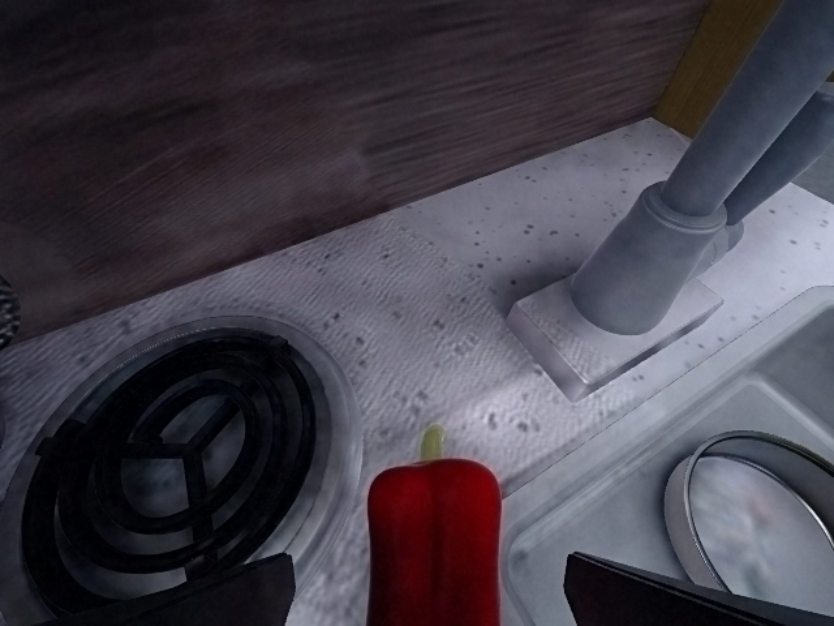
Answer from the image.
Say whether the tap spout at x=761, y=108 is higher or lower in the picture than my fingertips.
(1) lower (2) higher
2
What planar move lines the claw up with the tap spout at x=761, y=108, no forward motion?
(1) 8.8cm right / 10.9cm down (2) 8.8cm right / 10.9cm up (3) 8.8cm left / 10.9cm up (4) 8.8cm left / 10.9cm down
2
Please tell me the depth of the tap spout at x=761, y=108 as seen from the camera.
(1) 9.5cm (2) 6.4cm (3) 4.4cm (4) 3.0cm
1
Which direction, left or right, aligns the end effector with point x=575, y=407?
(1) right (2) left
1
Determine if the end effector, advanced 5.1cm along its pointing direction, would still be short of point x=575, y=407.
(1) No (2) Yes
2
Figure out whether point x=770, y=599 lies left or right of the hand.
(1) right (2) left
1
